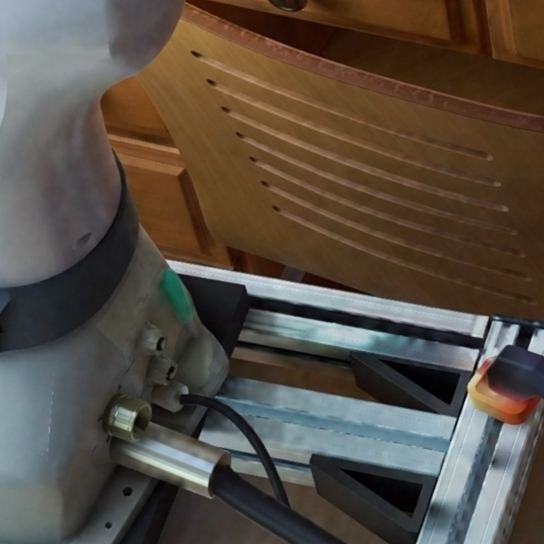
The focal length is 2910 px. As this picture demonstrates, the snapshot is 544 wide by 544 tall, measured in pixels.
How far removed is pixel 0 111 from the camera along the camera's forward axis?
4.511 ft

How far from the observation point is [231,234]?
6.952 ft

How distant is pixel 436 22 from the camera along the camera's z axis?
196.3cm

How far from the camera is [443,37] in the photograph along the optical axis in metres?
1.974

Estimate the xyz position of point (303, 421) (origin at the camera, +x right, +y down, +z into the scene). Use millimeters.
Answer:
(17, 83, 1621)

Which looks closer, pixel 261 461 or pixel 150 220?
pixel 261 461

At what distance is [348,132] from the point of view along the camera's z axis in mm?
1810

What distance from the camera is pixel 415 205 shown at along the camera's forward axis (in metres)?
1.884

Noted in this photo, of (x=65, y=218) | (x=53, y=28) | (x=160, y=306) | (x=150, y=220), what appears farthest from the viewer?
(x=150, y=220)

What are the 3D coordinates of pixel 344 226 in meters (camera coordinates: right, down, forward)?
(0.049, -0.031, 1.983)

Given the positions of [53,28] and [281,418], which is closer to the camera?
[53,28]

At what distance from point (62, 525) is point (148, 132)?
0.730m

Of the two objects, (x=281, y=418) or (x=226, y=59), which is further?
(x=226, y=59)

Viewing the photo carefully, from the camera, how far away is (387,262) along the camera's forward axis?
6.583ft

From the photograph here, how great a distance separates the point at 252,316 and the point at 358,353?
68 millimetres

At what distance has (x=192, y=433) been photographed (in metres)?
1.602

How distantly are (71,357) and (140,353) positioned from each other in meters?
0.049

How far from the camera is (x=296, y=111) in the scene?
182.1 cm

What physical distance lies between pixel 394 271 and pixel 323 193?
102 millimetres

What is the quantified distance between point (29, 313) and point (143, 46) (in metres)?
0.216

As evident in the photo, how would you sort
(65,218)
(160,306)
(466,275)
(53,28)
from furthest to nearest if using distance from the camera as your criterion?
(466,275) → (160,306) → (65,218) → (53,28)

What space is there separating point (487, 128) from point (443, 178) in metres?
0.108

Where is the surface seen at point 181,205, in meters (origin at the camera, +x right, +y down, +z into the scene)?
(-0.071, -0.052, 2.286)
